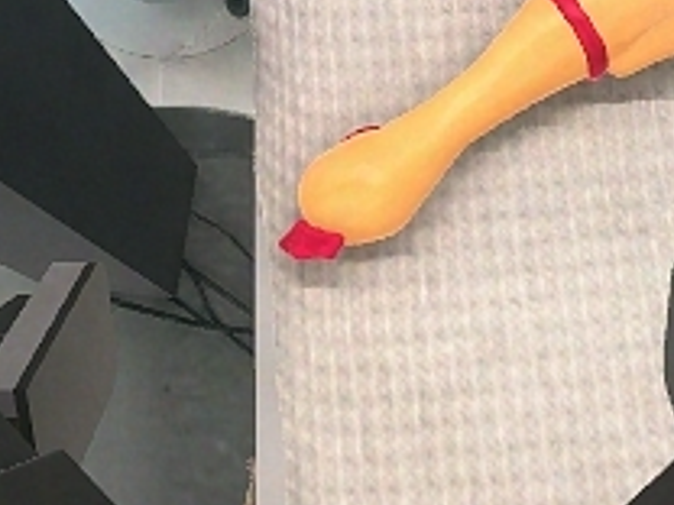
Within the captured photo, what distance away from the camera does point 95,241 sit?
91.0cm

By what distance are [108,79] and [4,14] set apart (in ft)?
0.662

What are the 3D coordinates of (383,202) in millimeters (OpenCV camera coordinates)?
(18, -19, 445)

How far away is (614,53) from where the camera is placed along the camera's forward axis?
45.3 cm

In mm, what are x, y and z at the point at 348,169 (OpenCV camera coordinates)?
(5, -32, 446)

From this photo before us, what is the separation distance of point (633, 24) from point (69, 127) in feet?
1.593

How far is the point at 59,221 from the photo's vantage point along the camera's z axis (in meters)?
0.828

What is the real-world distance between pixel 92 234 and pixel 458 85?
50.3 cm

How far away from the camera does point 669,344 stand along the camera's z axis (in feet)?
0.569

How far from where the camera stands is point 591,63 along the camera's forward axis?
0.452m

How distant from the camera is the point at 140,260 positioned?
1.041 metres

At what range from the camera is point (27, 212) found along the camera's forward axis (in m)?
0.807

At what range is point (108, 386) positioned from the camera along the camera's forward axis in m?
0.179

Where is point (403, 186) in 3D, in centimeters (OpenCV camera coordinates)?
(2.6, -2.6, 44.7)

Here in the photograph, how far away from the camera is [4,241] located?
0.948 meters
